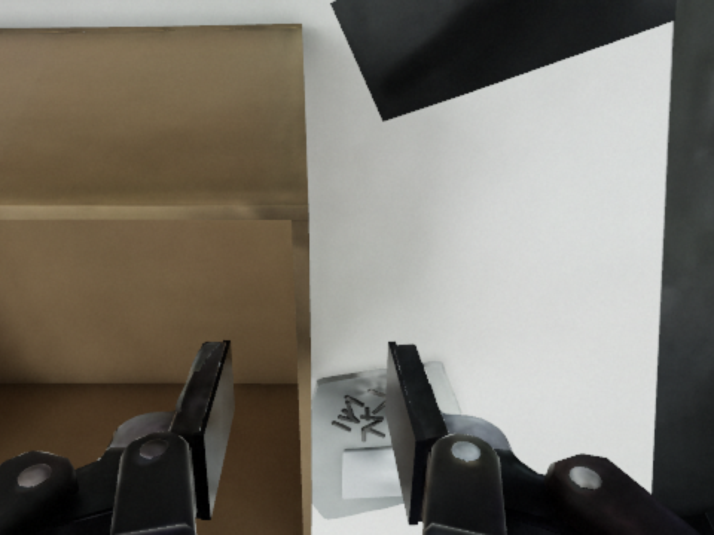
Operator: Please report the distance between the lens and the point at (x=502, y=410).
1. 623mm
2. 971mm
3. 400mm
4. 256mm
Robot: 3.
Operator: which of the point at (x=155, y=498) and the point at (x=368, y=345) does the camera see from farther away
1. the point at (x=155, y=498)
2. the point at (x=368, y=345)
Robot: 2.
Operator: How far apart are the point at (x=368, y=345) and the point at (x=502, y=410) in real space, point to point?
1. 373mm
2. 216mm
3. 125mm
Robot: 3.
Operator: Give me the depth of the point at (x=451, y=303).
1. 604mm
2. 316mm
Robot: 2.
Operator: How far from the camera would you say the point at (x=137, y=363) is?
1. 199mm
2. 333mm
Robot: 2.
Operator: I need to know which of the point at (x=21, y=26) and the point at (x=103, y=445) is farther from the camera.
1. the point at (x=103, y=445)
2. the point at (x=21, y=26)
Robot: 1.
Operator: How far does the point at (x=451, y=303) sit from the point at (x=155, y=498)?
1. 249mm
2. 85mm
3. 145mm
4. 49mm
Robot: 1.
